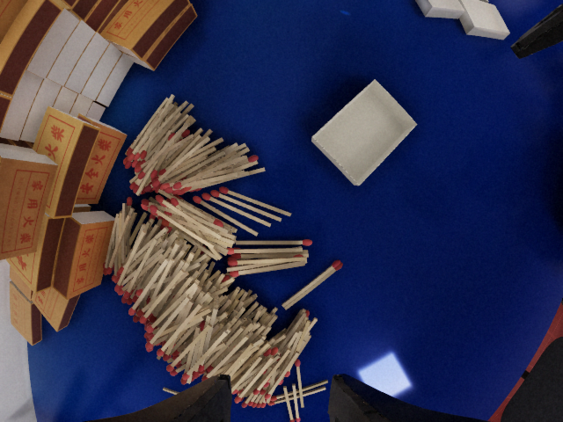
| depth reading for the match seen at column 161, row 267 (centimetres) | 11.4 |
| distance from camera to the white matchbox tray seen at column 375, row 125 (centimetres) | 14.1 |
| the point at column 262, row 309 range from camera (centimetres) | 13.6 |
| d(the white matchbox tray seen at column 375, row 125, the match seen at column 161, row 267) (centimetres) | 13.9 |
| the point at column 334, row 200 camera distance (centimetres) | 14.3 |
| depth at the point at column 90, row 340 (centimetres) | 14.8 |
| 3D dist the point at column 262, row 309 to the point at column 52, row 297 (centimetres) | 15.8 |
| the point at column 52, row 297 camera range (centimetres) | 13.2 |
